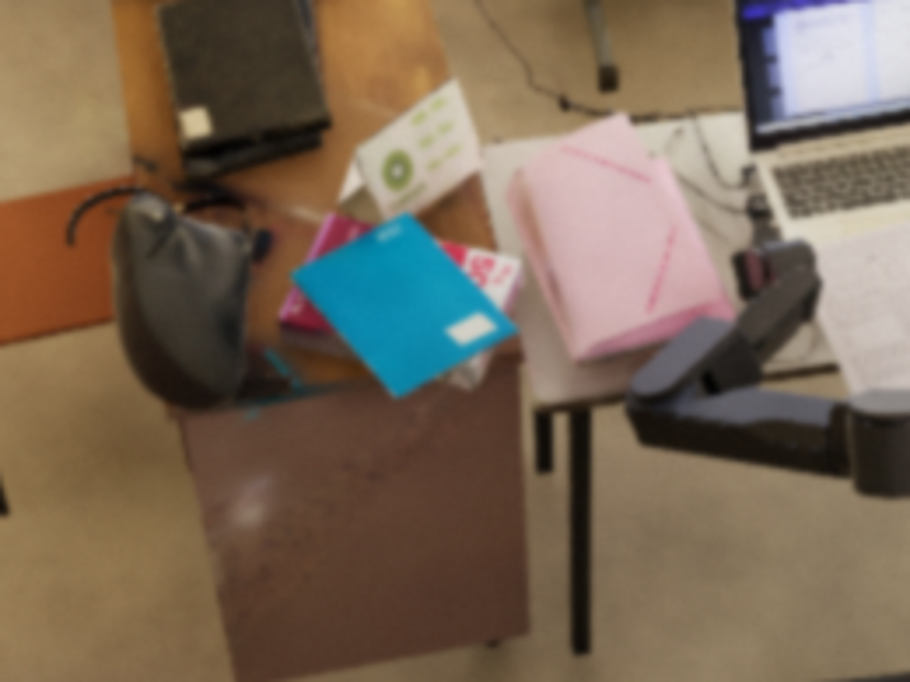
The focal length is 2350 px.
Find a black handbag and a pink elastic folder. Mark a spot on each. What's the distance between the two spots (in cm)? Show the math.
Black handbag: at (166, 313), depth ≈ 320.5 cm
Pink elastic folder: at (561, 204), depth ≈ 337.4 cm
Gap in the image plane ≈ 56.0 cm
Depth gap = 337.4 - 320.5 = 16.9 cm
Total distance = √(gap in the image plane² + depth gap²) = √(56.0² + 16.9²) = 58.5 cm
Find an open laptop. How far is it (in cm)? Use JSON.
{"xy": [887, 57], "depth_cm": 358.4}
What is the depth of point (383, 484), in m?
3.473
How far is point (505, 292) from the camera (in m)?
3.313
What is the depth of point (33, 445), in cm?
416.3
